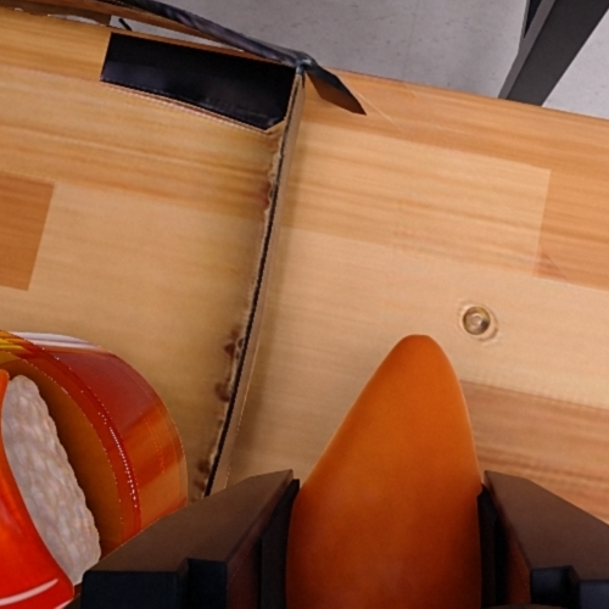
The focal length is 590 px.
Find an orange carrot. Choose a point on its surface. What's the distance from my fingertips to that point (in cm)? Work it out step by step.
Where the fingertips would meet: at (385, 533), depth ≈ 10.3 cm
Orange carrot: at (406, 530), depth ≈ 8.1 cm
Forward = object depth − fingertip depth = 8.1 − 10.3 = -2.2 cm
Right of the fingertips ≈ 0.3 cm
Down from the fingertips ≈ -1.0 cm
Distance = √(forward² + right² + down²) = √((-2.2)² + 0.3² + (-1.0)²) = 2.4 cm
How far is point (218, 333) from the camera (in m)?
0.157
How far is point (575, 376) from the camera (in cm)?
15.6
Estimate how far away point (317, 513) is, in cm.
8.6
